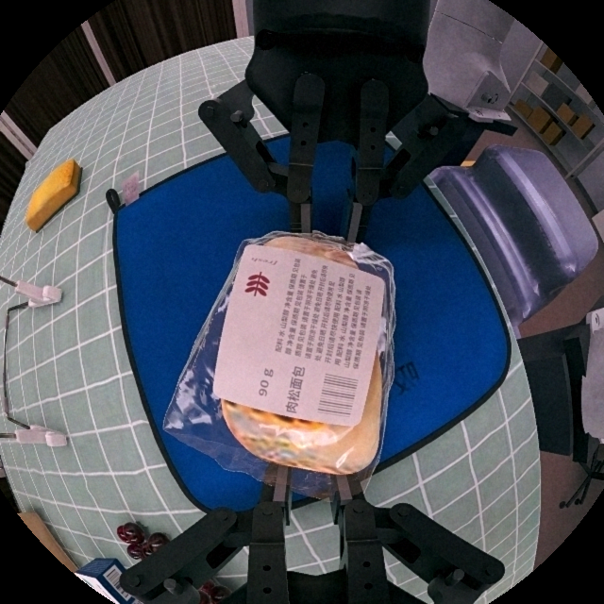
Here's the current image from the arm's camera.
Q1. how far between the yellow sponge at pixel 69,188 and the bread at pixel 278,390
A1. Roughly 0.351 m

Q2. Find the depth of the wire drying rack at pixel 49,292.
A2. Roughly 0.149 m

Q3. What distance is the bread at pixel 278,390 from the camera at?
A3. Roughly 0.084 m

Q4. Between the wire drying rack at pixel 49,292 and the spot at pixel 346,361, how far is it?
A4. Roughly 0.275 m

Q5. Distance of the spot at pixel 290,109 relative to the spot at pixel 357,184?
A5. Roughly 0.051 m

